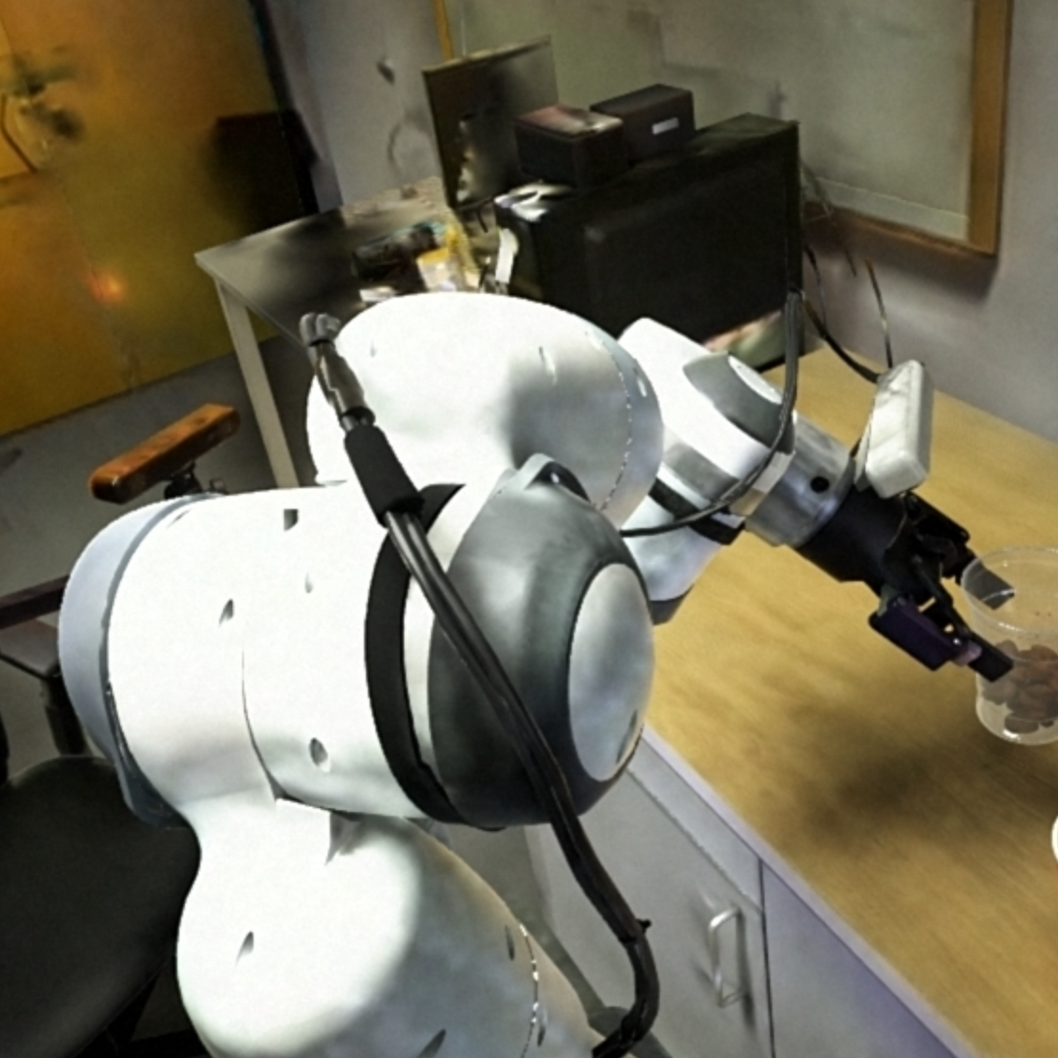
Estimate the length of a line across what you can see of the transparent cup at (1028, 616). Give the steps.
Real size ≈ 14.1 cm
Edge pixels: (987, 729), (1053, 549)
Apparent size = √((1053 - 987)² + (729 - 549)²) = 192 px
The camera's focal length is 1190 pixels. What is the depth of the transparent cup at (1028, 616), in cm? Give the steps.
Depth = focal length · real size / apparent size = 1190 · 14.1 / 192 = 87.4 cm
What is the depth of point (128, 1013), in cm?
188.0
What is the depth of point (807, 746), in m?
1.068
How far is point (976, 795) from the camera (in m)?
0.991
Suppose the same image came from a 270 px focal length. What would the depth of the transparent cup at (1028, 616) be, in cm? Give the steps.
Depth = focal length · real size / apparent size = 270 · 14.1 / 192 = 19.8 cm
